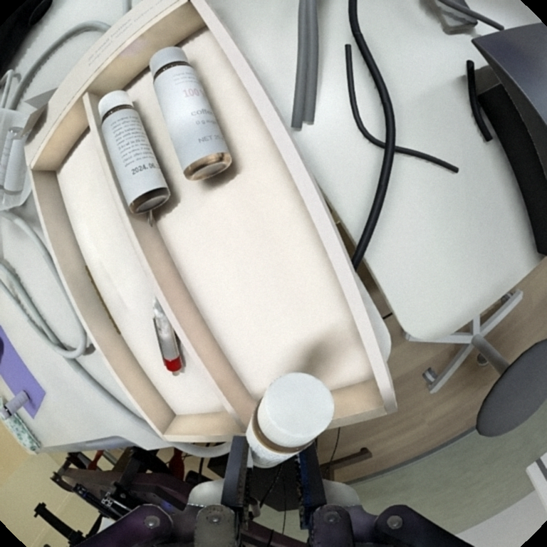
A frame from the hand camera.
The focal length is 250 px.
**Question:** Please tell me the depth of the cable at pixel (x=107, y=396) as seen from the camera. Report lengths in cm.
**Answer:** 21 centimeters

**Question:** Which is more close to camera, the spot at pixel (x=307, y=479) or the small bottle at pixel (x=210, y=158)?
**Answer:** The spot at pixel (x=307, y=479)

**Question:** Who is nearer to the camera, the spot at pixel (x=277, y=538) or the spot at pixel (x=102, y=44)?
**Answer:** The spot at pixel (x=102, y=44)

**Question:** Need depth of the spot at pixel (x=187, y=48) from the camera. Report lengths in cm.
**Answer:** 10 centimeters

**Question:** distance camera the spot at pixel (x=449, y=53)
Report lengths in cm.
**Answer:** 9 centimeters

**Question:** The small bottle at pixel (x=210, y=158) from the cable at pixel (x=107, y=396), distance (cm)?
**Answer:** 26 centimeters

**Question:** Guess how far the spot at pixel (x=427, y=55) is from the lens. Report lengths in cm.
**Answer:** 10 centimeters

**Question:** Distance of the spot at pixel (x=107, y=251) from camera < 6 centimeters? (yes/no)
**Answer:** No

